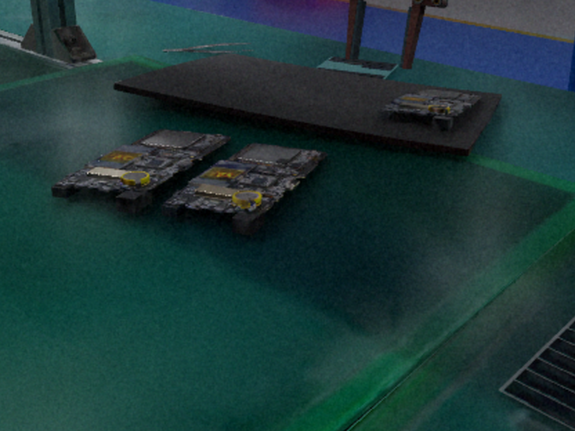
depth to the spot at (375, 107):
74.7 centimeters.
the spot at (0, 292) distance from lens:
44.8 centimeters.
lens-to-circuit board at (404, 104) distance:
71.1 centimeters.
